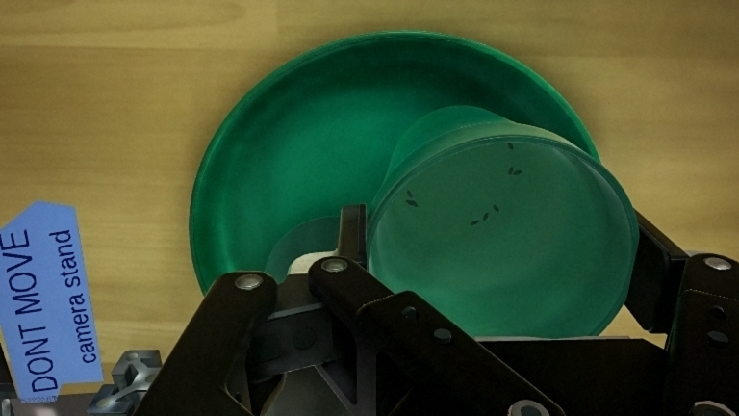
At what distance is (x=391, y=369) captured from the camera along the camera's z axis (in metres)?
0.099

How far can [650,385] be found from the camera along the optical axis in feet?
0.282

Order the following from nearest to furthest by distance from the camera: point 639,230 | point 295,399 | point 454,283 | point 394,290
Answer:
point 639,230, point 394,290, point 454,283, point 295,399

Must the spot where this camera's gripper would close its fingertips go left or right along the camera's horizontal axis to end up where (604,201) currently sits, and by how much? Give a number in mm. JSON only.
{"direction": "right", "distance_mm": 32}

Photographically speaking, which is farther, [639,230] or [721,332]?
[639,230]

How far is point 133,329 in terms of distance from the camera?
280 millimetres

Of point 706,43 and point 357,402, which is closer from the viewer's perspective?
point 357,402

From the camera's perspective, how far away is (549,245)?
0.185 meters

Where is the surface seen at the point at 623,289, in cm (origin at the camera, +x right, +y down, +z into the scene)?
(7.0, 2.2, 14.6)

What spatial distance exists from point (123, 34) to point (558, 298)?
0.199 m

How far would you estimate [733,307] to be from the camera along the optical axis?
0.095m

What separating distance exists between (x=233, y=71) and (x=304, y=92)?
0.104ft

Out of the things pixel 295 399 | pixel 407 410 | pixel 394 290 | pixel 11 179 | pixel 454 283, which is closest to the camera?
pixel 407 410

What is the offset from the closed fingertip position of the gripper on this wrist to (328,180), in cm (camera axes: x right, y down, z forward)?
(-5.4, -1.7, 7.2)

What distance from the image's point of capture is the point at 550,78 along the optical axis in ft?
0.753

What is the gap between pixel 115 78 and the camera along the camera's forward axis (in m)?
0.228

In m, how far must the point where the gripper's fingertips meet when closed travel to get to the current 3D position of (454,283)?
0.032

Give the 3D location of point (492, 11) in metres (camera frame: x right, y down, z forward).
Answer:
(0.051, -0.081, 0.218)

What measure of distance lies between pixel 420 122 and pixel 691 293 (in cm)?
11.7

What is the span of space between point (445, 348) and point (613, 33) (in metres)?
0.190

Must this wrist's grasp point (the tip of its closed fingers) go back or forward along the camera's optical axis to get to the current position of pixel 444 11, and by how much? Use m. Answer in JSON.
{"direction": "forward", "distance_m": 0.046}

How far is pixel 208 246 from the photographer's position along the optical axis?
24.6 centimetres

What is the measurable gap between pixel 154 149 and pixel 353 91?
0.095m

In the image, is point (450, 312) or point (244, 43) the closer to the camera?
point (450, 312)

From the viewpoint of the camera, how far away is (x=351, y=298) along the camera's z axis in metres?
0.106

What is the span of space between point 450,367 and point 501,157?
14.7cm

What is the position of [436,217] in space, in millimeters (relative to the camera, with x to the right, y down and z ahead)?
(28, 4, 225)
